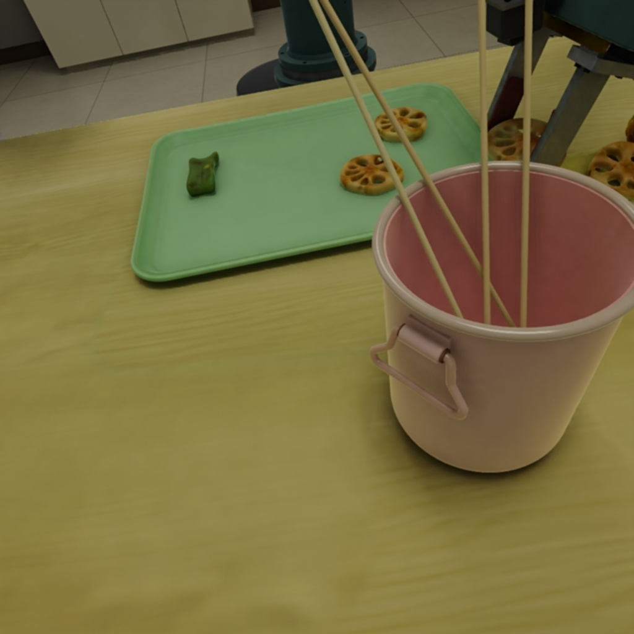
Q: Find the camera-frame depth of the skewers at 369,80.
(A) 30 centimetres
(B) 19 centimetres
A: (B) 19 centimetres
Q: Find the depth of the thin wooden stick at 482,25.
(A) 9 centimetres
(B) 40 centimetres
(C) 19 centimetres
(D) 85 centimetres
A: (C) 19 centimetres
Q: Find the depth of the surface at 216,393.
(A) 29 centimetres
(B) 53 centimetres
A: (A) 29 centimetres
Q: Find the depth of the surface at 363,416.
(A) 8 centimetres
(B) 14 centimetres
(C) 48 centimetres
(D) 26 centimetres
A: (D) 26 centimetres
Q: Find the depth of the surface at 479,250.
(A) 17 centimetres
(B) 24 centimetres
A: (B) 24 centimetres
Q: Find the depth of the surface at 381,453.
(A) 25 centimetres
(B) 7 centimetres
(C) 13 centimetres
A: (A) 25 centimetres
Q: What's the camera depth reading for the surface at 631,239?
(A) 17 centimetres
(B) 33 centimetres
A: (A) 17 centimetres
